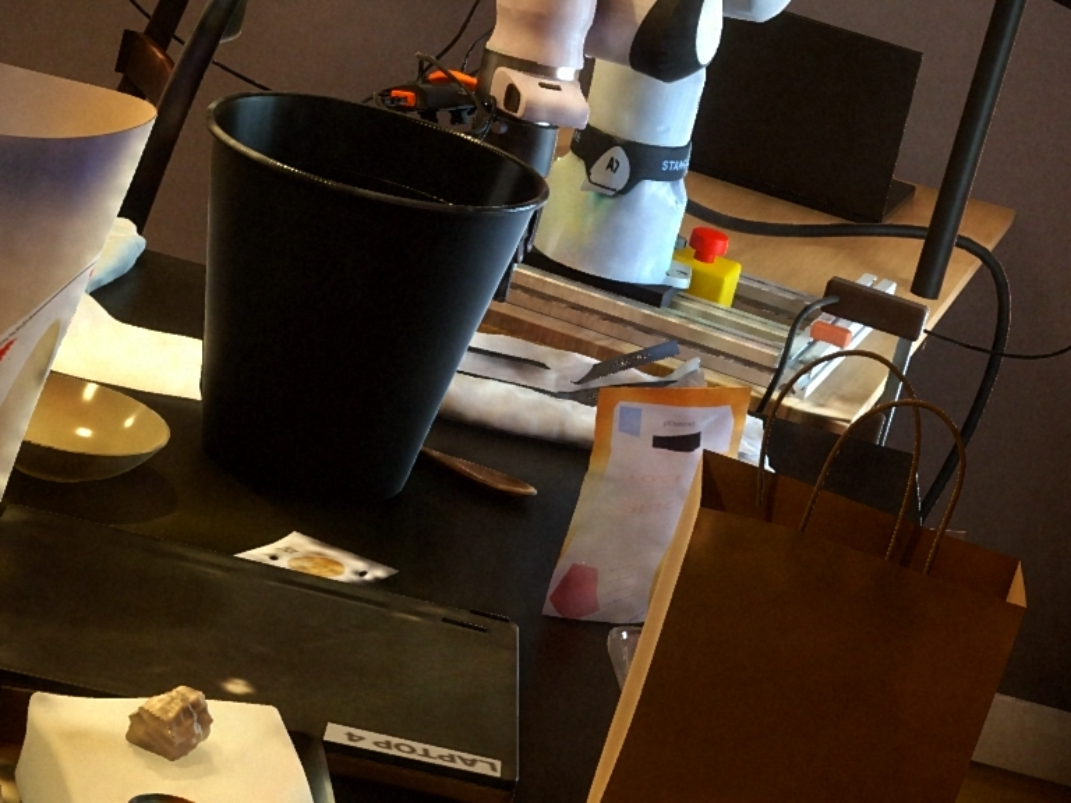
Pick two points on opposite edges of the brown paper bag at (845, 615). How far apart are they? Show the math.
Physical size ≈ 22.5 cm
Edges: (666, 556), (1004, 668)
Apparent size = √((1004 - 666)² + (668 - 556)²) = 356 px
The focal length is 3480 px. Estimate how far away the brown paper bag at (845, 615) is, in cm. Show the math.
Depth = focal length × physical size / apparent size = 3480 × 22.5 / 356 = 219.9 cm
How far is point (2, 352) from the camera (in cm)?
245.6
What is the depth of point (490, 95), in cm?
306.0
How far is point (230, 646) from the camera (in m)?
2.396
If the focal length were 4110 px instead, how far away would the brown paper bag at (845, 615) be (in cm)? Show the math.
Depth = focal length × physical size / apparent size = 4110 × 22.5 / 356 = 259.8 cm
